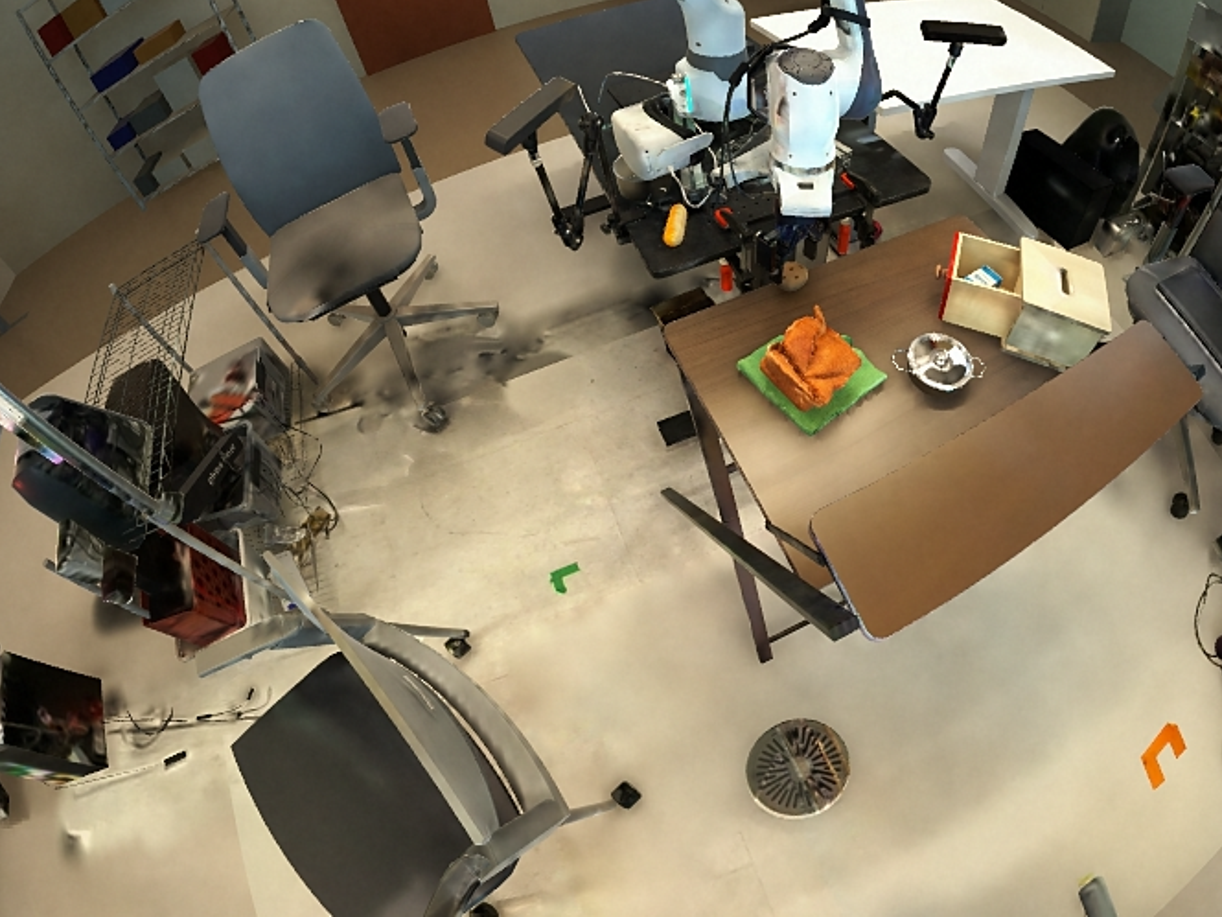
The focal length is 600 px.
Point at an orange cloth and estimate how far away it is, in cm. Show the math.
Location: (801, 378)
Edges: (784, 333), (837, 390)
Apparent span = √((837 - 784)² + (390 - 333)²) = 78 px
Actual span ≈ 10.0 cm
Distance from the camera = focal length · actual span / apparent span = 600 · 10.0 / 78 = 76.9 cm
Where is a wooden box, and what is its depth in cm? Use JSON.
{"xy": [1035, 312], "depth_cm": 69.4}
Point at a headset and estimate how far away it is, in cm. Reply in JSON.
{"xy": [632, 126], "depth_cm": 95.8}
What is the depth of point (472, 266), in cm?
214.2
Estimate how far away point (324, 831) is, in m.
0.727
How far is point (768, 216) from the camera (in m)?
0.990
